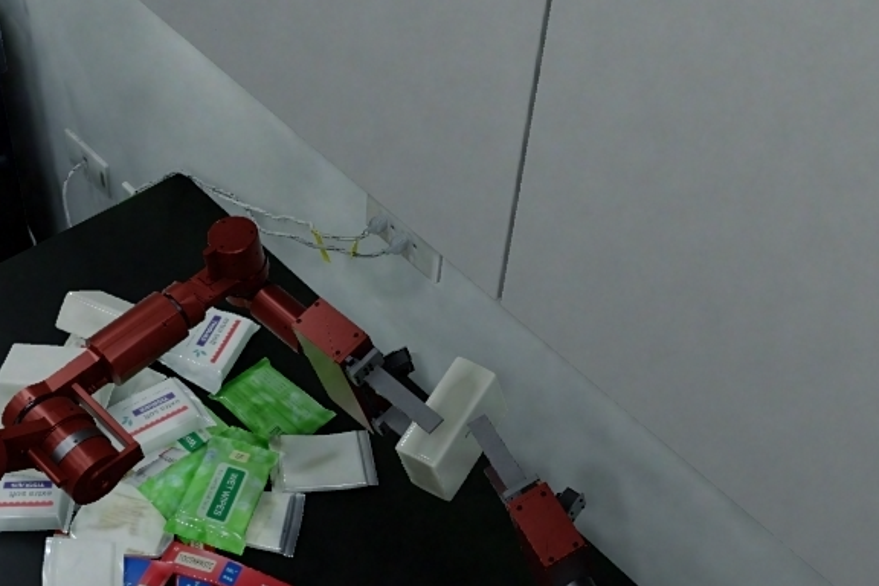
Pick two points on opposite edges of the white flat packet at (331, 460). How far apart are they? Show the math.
True size ≈ 11.9 cm
Endpoints: (276, 464), (373, 458)
Size in pixels = √((373 − 276)² + (464 − 458)²) = 97 px
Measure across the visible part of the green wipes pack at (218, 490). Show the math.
True size ≈ 8.2 cm
Endpoints: (192, 480), (256, 505)
Size in pixels = √((256 − 192)² + (505 − 480)²) = 69 px
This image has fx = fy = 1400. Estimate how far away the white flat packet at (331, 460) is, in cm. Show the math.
Depth = focal length × true size / size in pixels = 1400 × 11.9 / 97 = 171.8 cm
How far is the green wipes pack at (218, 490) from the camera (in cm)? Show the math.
Depth = focal length × true size / size in pixels = 1400 × 8.2 / 69 = 166.4 cm
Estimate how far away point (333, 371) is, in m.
1.440
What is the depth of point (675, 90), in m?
0.759
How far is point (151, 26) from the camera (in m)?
1.893
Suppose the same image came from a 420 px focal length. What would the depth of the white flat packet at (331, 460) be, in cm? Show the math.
Depth = focal length × true size / size in pixels = 420 × 11.9 / 97 = 51.5 cm
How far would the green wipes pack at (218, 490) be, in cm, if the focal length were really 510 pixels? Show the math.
Depth = focal length × true size / size in pixels = 510 × 8.2 / 69 = 60.6 cm
